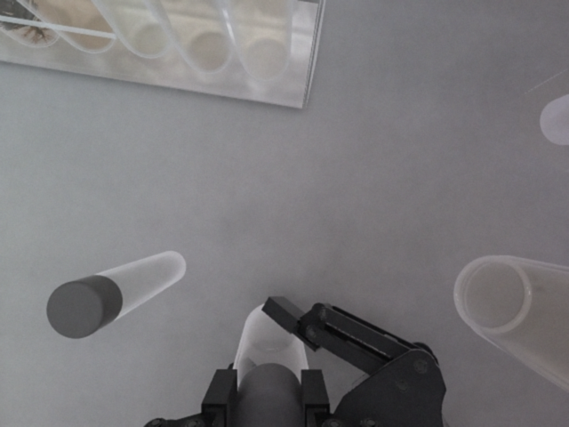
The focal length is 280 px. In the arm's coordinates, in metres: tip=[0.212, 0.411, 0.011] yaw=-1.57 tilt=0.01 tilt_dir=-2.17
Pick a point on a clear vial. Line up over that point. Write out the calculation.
Clear vial: at (166, 264)
Spot straight below the gripper: (274, 326)
Offset right in the image ≈ -0.059 m
Offset up in the image ≈ 0.041 m
Image right, in the arm's axes = (cos(yaw), sin(yaw)) = (cos(-1.57), sin(-1.57)) = (0.001, -1.000)
Image up, in the arm's axes = (-sin(yaw), cos(yaw)) = (1.000, 0.001)
Move = offset right · image right + offset up · image up = -0.059 · (0.001, -1.000) + 0.041 · (1.000, 0.001) = (0.041, 0.059) m
New position = tip + move = (0.212, 0.411) + (0.041, 0.059) = (0.253, 0.470) m
Length of the move = √(0.041² + 0.059²) = 0.072 m
Lined up before moving (within 0.02 m)? 0.072 ≥ 0.02, so no
